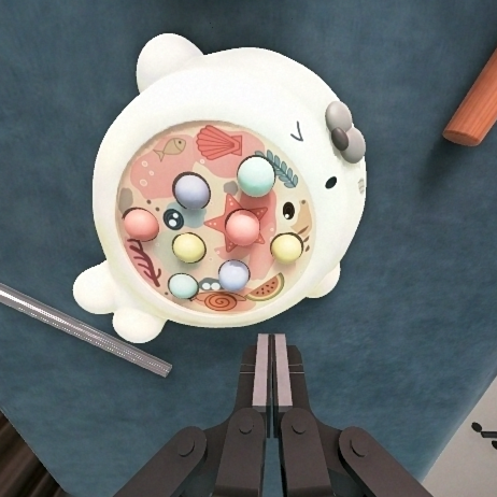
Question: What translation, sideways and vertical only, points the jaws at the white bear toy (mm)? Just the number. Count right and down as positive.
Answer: (-13, -75)

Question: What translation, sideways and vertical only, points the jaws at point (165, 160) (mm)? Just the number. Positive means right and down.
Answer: (-66, -86)

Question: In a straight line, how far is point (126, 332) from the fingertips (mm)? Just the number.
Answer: 145

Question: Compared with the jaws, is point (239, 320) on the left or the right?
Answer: left

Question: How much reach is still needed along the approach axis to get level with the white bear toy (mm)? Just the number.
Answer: 56

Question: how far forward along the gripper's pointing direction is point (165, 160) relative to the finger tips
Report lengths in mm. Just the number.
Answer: 74

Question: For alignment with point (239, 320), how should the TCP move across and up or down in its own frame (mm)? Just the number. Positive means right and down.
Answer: (-27, 39)

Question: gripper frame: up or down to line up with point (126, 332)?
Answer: down

